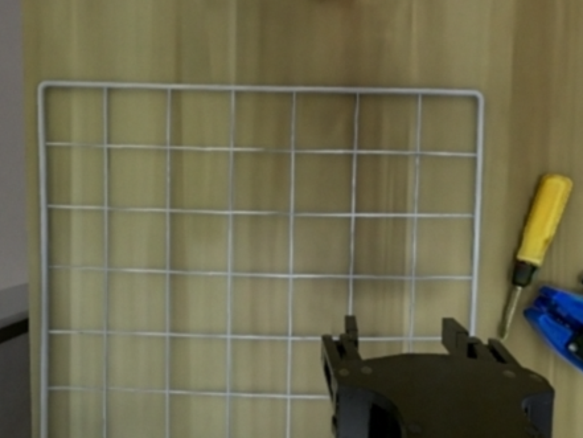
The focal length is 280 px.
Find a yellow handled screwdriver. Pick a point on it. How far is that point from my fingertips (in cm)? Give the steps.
Where the fingertips would meet: at (399, 332), depth ≈ 18.2 cm
Yellow handled screwdriver: at (544, 233), depth ≈ 21.0 cm
Ahead = object depth − fingertip depth = 21.0 − 18.2 = 2.8 cm
Right of the fingertips ≈ 11.5 cm
Down from the fingertips ≈ -6.1 cm
Distance = √(ahead² + right² + down²) = √(2.8² + 11.5² + (-6.1)²) = 13.3 cm
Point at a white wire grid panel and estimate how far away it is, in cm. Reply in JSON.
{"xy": [41, 106], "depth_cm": 21.8}
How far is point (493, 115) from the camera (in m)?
0.22
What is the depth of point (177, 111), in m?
0.22
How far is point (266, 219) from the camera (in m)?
0.23
